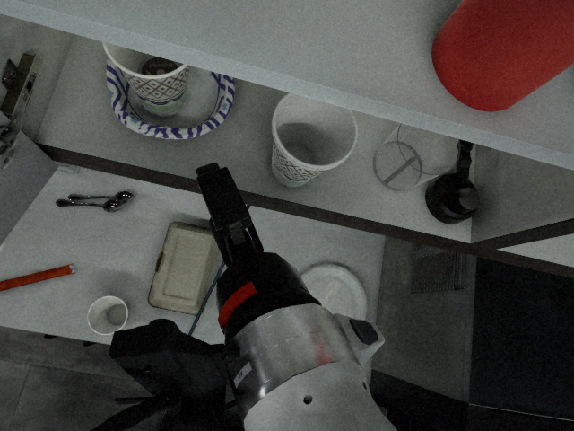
- How far away does the clear container at (x=396, y=162) sit from the point where this was shot?
- The clear container at (x=396, y=162) lies at roughly 47.3 centimetres from the camera.
- How far away does pixel (x=495, y=373) sit from the point where this was shot?
- Pixel (x=495, y=373) lies at roughly 72.9 centimetres from the camera.
- How far away does the white patterned paper cup at (x=297, y=171) sit from the point where this was shot?
- The white patterned paper cup at (x=297, y=171) lies at roughly 42.6 centimetres from the camera.
- How far away does the beige container at (x=179, y=285) sit from the point where this was shot?
- The beige container at (x=179, y=285) lies at roughly 101.8 centimetres from the camera.
- How far away does the orange-red stick at (x=22, y=281) sit from the point where this was shot?
- The orange-red stick at (x=22, y=281) lies at roughly 100.9 centimetres from the camera.
- How far away does pixel (x=492, y=206) sit from the point where this was shot?
- Pixel (x=492, y=206) lies at roughly 51.1 centimetres from the camera.
- Can you tell if pixel (x=126, y=192) is closer to the camera than pixel (x=556, y=250)?
- no
- How far off is pixel (x=309, y=285) from whoever took this picture?
- Along the camera's viewing axis, pixel (x=309, y=285) is 115.4 centimetres out.
